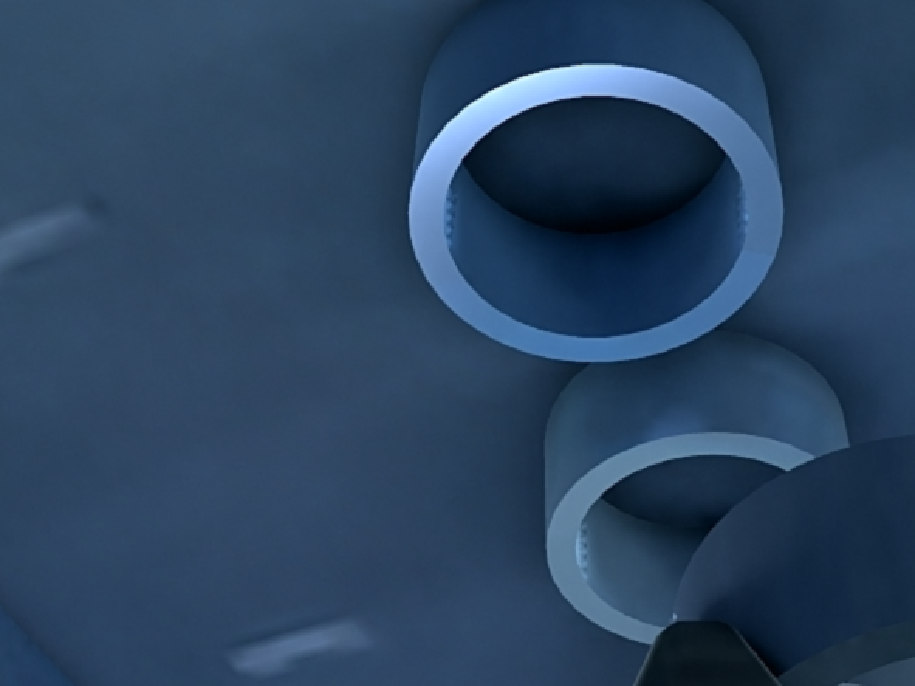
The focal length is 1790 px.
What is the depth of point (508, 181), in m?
0.12
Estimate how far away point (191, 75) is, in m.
0.12
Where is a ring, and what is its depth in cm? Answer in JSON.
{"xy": [657, 271], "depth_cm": 12.2}
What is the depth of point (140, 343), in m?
0.14
